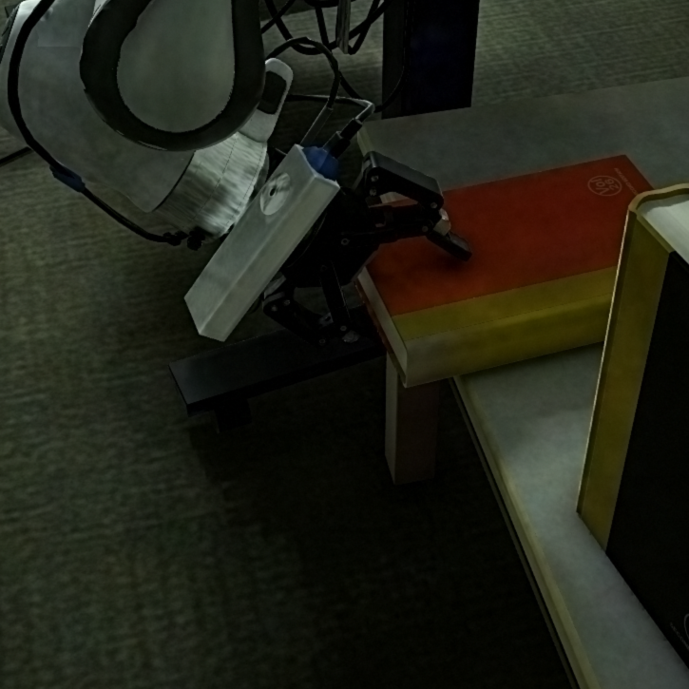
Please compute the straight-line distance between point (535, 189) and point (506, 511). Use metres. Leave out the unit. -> 0.31
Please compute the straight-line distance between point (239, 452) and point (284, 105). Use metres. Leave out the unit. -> 0.73
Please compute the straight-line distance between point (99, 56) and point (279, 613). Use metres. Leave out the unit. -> 0.73
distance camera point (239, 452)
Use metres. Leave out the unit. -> 1.37
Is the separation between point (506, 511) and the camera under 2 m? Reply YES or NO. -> YES
